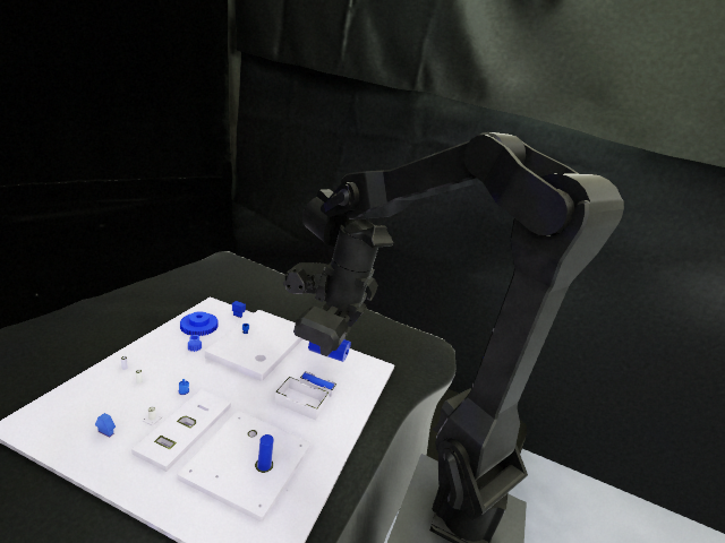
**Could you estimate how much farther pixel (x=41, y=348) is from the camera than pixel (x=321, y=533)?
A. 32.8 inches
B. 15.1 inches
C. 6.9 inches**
C

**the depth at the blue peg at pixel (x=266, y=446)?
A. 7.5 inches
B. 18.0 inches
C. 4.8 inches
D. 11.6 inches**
B

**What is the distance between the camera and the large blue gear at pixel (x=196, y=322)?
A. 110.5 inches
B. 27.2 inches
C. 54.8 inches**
B

